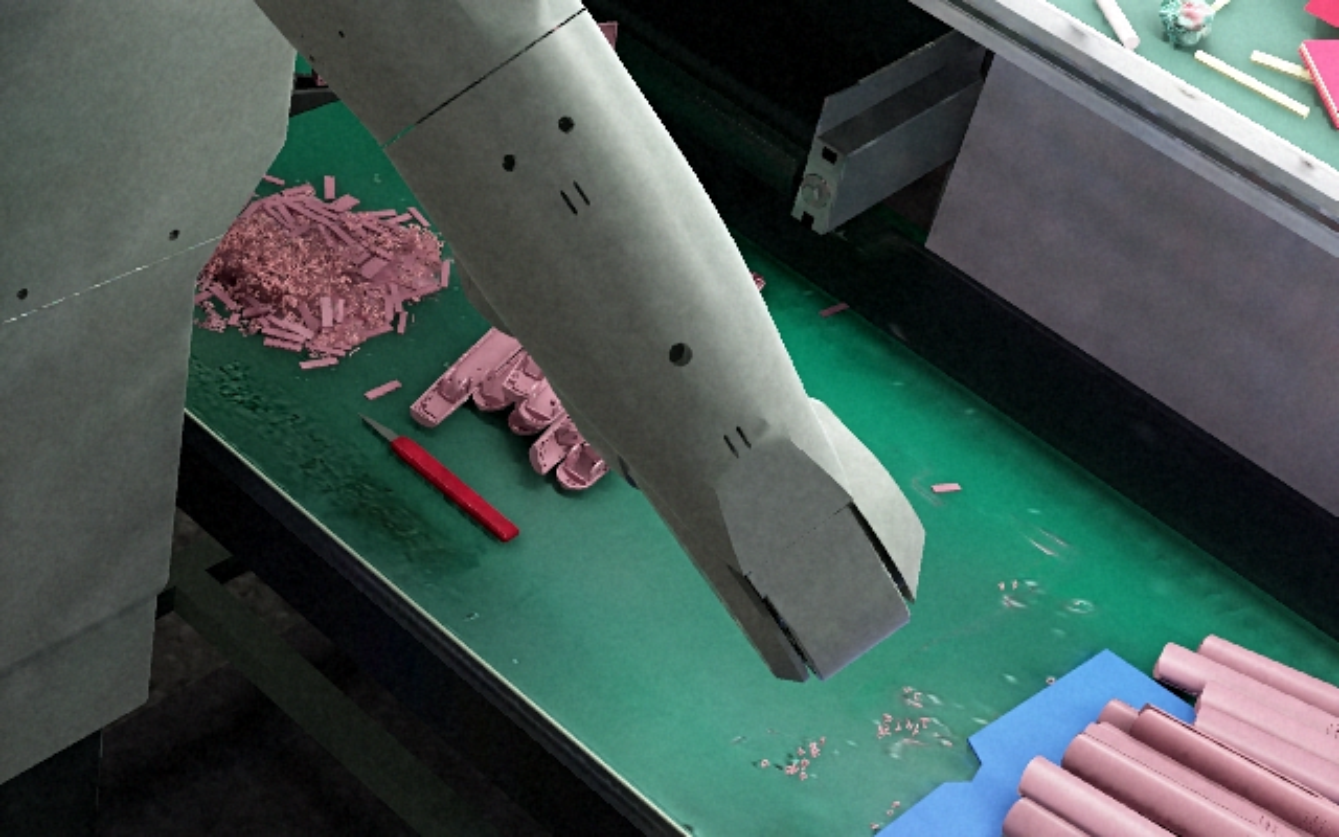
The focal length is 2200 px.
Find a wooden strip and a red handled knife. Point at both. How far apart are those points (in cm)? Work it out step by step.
Wooden strip: pixel (1260, 86), depth ≈ 139.7 cm
Red handled knife: pixel (501, 526), depth ≈ 151.1 cm
Difference across the image ≈ 56.7 cm
Depth difference = 151.1 - 139.7 = 11.4 cm
Total distance = √(difference across the image² + depth difference²) = √(56.7² + 11.4²) = 57.8 cm
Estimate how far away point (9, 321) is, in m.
1.221
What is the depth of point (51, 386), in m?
1.279
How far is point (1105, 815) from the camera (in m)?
1.375
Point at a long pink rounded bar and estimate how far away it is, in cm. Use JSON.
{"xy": [1204, 670], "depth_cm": 152.9}
